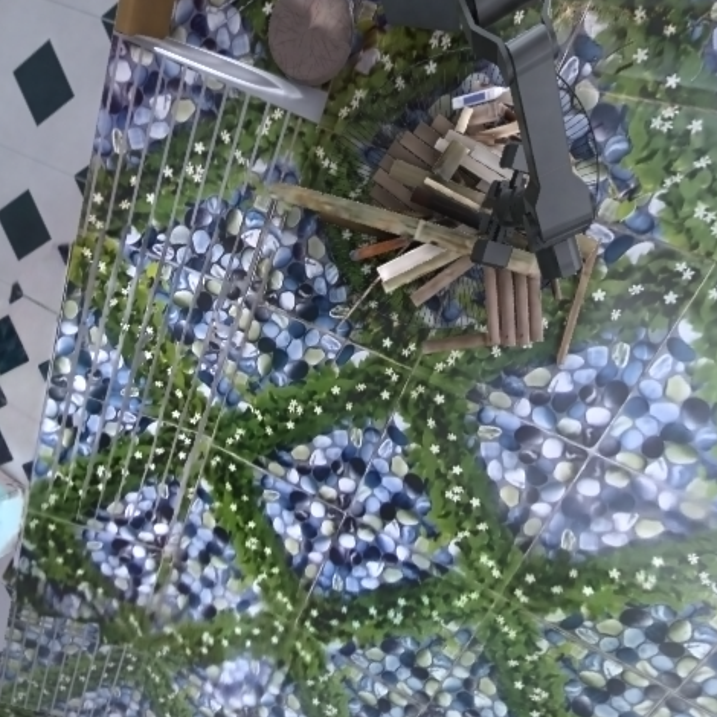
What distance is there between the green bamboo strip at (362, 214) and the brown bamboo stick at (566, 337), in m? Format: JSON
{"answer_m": 0.467}
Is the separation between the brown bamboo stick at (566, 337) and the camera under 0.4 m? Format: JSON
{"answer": false}
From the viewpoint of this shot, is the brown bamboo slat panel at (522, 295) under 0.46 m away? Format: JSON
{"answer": false}
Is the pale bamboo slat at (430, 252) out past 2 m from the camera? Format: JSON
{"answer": false}
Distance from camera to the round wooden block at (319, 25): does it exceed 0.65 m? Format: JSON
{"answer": true}
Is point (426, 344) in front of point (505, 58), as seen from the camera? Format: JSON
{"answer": false}
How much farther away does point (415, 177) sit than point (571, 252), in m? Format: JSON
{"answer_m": 0.220}
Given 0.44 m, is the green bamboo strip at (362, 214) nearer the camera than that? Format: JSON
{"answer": false}
